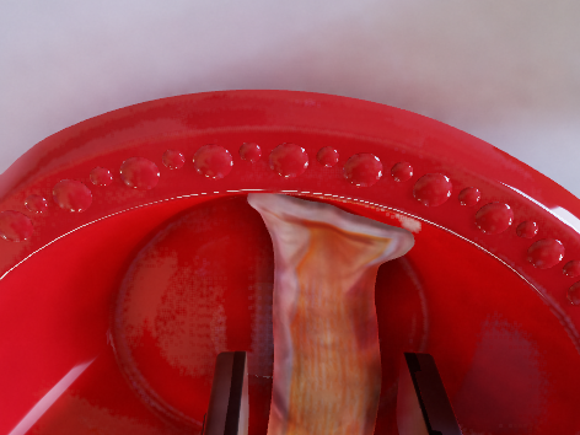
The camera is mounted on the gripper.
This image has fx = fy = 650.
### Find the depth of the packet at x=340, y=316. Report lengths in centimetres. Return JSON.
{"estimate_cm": 14.2}

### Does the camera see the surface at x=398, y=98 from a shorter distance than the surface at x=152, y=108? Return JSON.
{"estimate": false}

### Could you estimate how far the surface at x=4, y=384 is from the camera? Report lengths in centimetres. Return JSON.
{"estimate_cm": 13.0}

